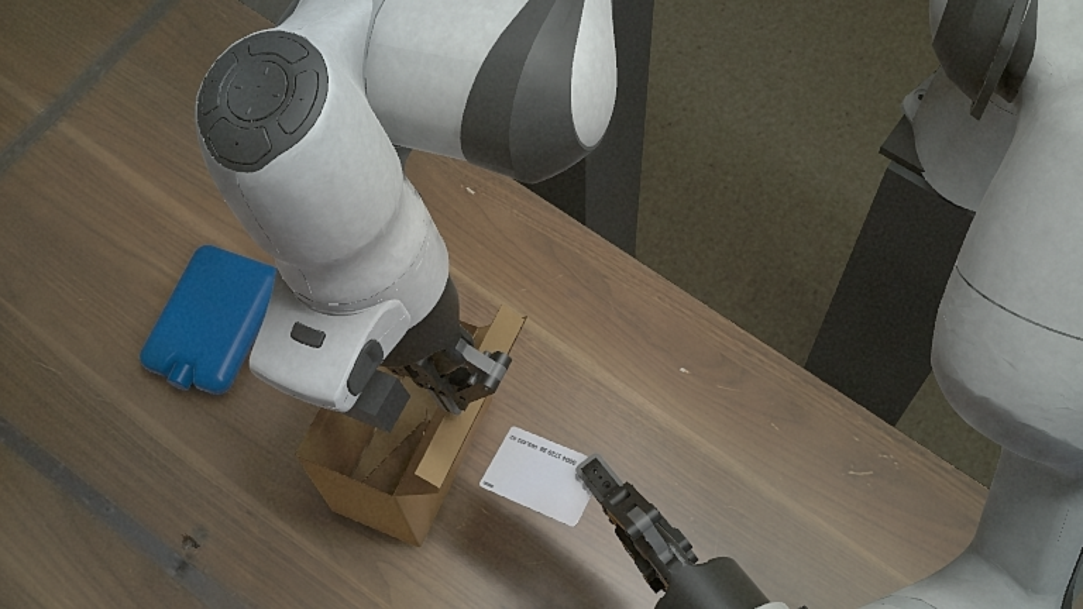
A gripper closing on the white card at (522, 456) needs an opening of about 53 millimeters.
